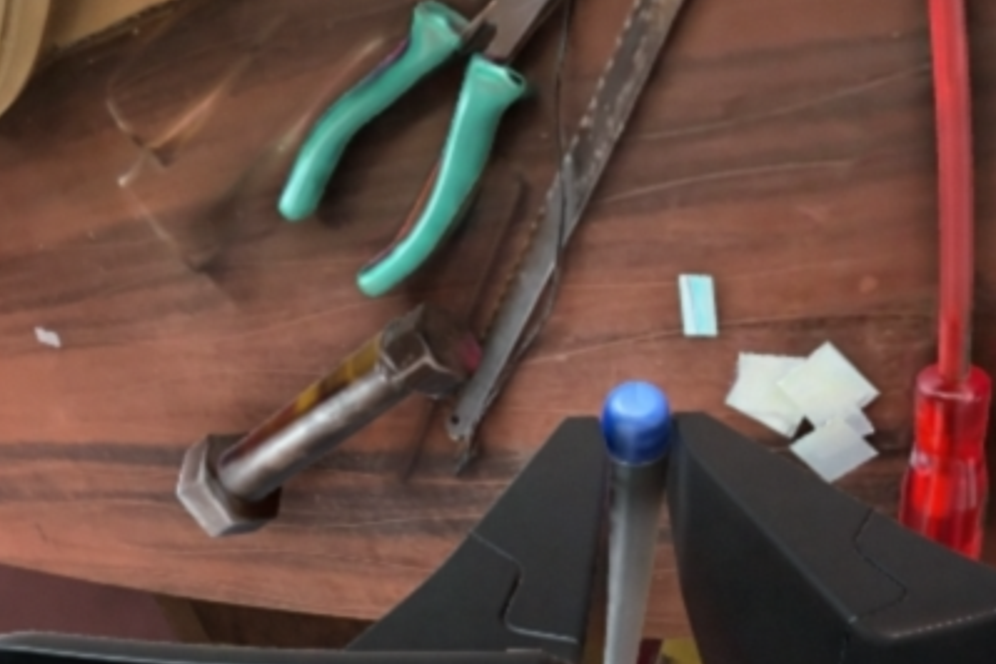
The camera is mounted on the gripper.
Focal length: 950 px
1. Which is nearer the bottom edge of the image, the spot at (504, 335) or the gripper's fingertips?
the gripper's fingertips
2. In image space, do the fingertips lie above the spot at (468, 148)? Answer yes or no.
no
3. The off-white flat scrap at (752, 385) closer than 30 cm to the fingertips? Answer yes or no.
yes
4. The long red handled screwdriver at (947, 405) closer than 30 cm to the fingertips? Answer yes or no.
yes
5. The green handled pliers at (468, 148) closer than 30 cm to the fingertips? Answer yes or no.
yes
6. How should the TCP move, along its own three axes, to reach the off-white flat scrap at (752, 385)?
right: 5.8 cm; down: 6.4 cm; forward: 15.1 cm
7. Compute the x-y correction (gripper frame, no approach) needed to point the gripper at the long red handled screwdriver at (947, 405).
right: 10.1 cm; down: 5.1 cm
